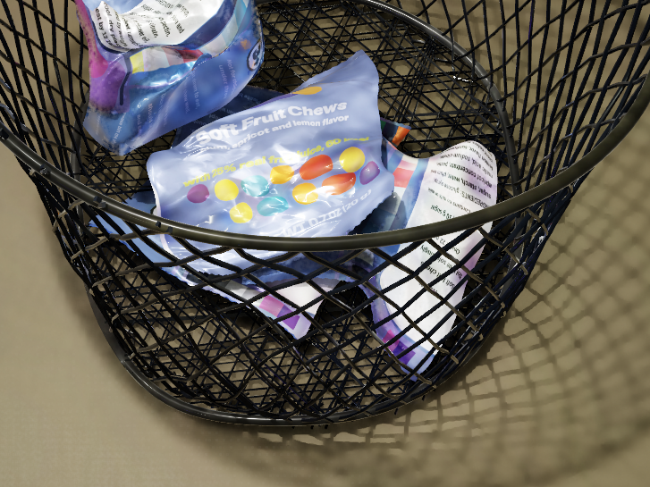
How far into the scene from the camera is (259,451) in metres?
0.578

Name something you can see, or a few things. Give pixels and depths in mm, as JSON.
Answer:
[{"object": "black wire basket", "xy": [101, 203], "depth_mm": 480}]

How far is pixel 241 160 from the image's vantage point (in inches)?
23.15

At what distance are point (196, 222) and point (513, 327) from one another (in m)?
0.091

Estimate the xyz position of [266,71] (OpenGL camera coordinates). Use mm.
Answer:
(-17, 50, -651)

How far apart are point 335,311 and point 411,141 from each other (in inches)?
2.39

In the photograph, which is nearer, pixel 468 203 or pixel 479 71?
pixel 468 203

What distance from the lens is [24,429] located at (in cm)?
58.0

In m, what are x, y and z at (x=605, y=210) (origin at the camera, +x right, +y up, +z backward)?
(0.079, 0.009, -0.627)

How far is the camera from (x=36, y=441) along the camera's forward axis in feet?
1.895

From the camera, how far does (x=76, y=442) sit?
57.8cm

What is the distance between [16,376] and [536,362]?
0.453 feet

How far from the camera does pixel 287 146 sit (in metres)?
0.590

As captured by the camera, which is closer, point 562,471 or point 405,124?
point 562,471

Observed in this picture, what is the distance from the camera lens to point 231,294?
51.2 cm

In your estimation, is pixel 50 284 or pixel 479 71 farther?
pixel 479 71

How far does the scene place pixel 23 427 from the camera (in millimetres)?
580

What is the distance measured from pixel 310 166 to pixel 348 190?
14 mm
